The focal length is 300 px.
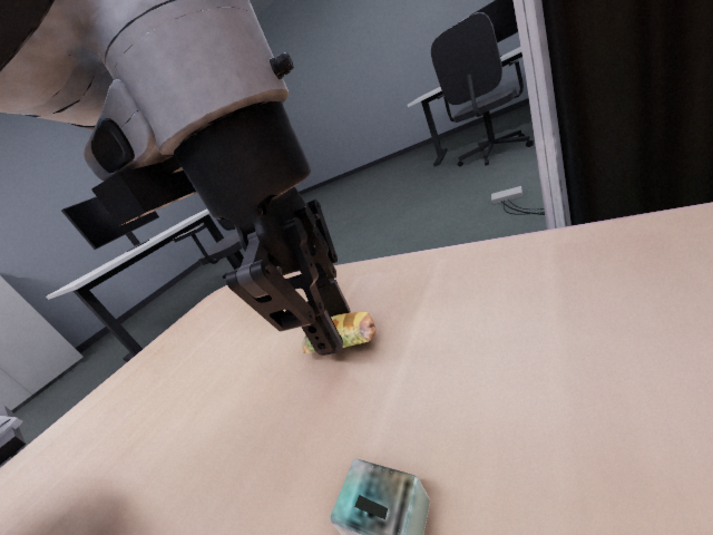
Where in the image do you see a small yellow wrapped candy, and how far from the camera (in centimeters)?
[348,326], 23.6 centimeters

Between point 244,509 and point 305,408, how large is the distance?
65mm

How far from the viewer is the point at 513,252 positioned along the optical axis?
274mm

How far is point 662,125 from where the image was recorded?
12.34 inches

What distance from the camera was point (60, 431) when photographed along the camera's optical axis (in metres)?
0.312

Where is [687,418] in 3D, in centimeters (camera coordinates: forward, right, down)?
(13.2, 12.9, 6.0)

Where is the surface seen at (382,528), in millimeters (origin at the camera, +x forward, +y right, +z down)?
(115, 9, 100)

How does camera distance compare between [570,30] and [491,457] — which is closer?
[491,457]

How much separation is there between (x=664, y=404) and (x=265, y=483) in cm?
19.8

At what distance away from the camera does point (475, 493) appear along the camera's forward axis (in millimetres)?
133

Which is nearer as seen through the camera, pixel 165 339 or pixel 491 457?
pixel 491 457

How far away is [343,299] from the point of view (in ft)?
0.847

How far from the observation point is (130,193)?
0.159 metres

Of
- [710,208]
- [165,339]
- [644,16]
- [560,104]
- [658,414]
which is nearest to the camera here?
[658,414]

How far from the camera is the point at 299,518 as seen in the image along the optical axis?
147mm

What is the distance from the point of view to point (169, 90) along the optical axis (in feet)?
0.438

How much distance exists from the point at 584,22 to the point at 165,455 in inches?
20.66

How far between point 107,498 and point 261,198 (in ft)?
0.826
